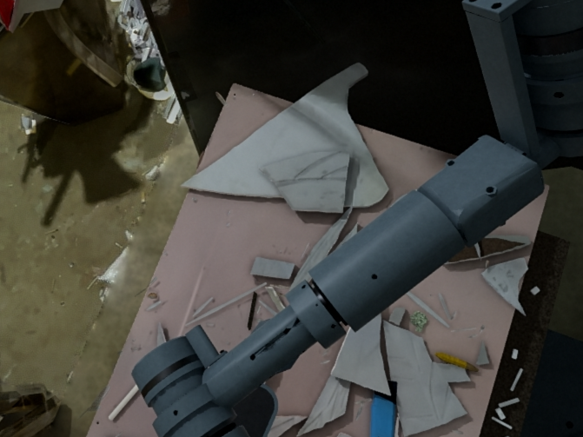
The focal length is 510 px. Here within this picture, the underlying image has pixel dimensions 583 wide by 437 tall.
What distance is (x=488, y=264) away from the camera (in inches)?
28.77

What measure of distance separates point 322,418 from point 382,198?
0.999 feet

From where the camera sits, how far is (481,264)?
731 millimetres

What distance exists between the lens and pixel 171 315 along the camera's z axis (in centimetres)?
72.4

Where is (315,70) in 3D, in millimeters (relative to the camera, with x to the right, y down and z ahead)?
(44, -278, 950)

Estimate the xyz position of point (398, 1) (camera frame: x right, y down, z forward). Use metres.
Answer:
(0.170, -0.349, 0.819)

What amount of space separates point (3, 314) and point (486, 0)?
155.8 centimetres

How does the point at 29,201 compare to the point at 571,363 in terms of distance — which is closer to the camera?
the point at 571,363

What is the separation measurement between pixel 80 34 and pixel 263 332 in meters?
1.453

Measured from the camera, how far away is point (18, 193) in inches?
59.21

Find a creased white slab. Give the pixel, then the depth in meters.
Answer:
(308, 177), 0.729 meters

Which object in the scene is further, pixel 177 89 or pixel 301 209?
pixel 177 89

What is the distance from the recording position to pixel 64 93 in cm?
150.6

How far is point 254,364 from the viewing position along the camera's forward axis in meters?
0.361

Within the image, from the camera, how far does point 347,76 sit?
75.3 cm

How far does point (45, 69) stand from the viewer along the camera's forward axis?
57.18 inches

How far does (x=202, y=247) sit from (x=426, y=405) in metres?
0.359

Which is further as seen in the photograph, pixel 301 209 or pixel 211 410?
pixel 301 209

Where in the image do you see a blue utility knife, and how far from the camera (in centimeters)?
(378, 418), 69.0 centimeters
